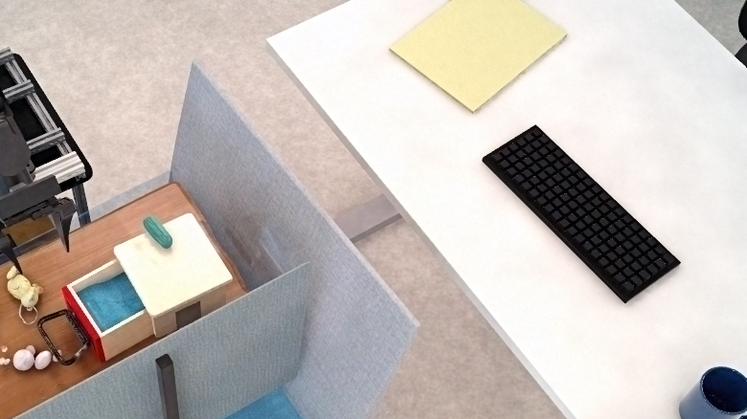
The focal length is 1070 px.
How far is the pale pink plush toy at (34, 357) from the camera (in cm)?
174.6
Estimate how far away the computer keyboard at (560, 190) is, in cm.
187.6
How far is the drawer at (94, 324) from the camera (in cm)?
178.3
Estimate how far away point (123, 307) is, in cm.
177.1
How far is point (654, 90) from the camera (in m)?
2.010
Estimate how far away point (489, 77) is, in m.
2.007
